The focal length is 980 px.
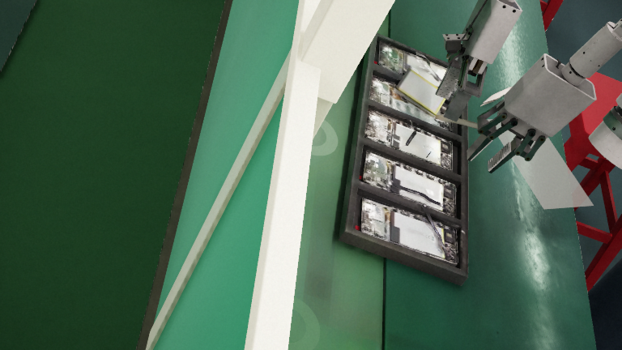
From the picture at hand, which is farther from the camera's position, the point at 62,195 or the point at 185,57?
the point at 185,57

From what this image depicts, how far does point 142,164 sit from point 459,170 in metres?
0.530

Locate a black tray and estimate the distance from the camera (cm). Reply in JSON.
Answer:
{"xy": [360, 147], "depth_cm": 152.5}

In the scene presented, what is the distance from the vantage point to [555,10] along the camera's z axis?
10.833 ft

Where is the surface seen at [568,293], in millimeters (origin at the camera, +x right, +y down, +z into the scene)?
(402, 185, 1523)

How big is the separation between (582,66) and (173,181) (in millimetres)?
604

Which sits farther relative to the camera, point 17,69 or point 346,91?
point 346,91

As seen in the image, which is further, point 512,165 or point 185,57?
point 512,165

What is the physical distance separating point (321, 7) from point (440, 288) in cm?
69.1

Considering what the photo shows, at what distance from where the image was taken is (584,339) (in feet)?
4.810

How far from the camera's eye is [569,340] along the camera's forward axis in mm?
1452

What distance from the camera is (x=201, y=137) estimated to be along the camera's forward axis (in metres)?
1.437

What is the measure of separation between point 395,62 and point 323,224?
0.427m

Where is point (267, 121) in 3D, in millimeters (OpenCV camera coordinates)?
(-39, -49, 885)

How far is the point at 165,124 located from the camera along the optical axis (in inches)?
56.46

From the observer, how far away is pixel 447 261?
1.438 m

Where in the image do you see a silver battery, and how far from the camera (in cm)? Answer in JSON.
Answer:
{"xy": [428, 101], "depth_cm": 167.9}

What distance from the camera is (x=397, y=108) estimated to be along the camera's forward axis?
1.644 m

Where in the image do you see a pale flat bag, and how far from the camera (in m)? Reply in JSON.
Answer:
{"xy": [539, 171], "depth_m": 1.707}

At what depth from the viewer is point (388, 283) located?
4.538 feet
